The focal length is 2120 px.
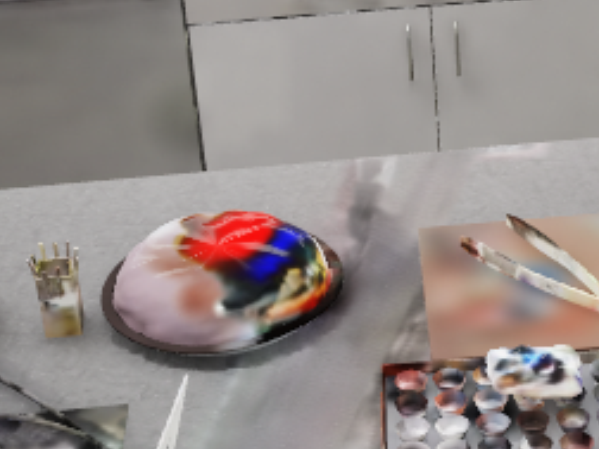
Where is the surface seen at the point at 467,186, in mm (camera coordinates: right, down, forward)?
(222, -51, 2808)

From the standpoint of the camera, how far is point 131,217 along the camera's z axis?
2.82 metres

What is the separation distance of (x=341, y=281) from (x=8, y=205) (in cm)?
53.0

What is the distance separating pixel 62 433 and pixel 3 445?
0.07 metres

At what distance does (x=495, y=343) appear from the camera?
2413 millimetres

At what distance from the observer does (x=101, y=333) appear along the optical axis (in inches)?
101.81

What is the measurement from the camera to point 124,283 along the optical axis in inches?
101.43

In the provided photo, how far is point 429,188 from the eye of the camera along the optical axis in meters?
2.81

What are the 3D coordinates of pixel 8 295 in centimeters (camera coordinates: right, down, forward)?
(-36.6, 9.0, 267.9)

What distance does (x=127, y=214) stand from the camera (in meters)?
2.82

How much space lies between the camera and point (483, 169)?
9.321 ft

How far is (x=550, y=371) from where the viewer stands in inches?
89.24

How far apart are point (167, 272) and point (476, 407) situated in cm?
46.3

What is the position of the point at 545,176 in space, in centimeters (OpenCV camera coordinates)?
(32.7, -6.3, 281.0)

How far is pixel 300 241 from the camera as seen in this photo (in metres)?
2.60
